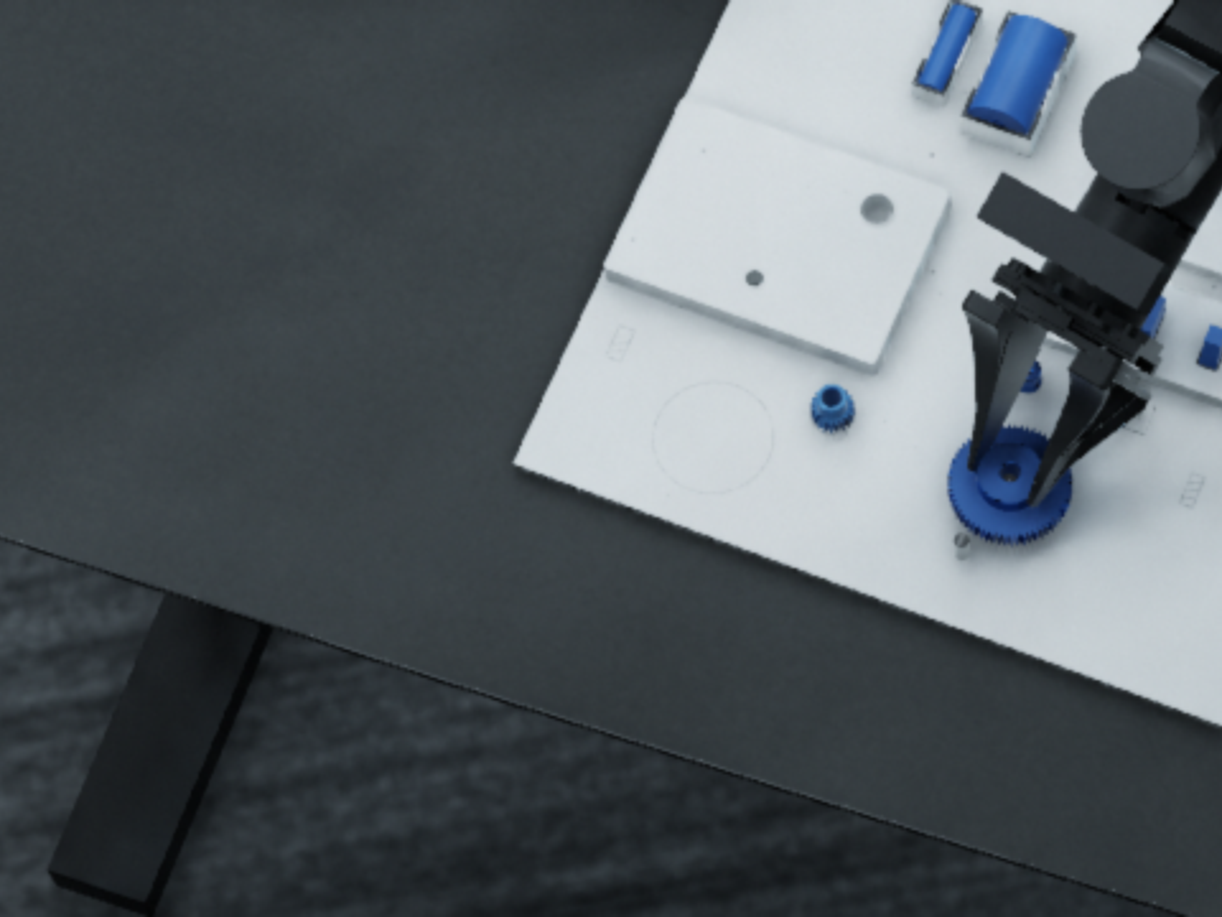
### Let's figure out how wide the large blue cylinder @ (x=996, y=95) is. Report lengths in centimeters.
roughly 3 cm

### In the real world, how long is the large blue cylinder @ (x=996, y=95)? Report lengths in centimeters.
roughly 6 cm

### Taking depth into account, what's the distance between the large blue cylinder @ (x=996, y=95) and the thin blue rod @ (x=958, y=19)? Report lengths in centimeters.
roughly 6 cm

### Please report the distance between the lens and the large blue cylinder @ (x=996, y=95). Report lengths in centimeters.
roughly 256 cm

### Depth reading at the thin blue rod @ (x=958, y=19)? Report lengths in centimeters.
roughly 260 cm

